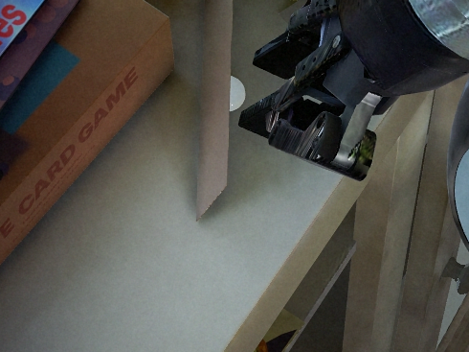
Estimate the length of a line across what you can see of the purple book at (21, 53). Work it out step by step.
True size ≈ 1.5 cm
Opposite edges: (11, 46), (35, 64)
Size in the image = √((35 - 11)² + (64 - 46)²) = 30 px
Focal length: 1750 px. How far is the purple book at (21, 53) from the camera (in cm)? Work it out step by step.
Distance = focal length × true size / size in the image = 1750 × 1.5 / 30 = 87.5 cm
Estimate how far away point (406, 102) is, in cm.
92.8
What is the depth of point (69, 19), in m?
0.86
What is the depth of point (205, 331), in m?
0.85
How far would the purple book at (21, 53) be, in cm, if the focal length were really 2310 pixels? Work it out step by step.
Distance = focal length × true size / size in the image = 2310 × 1.5 / 30 = 115.5 cm
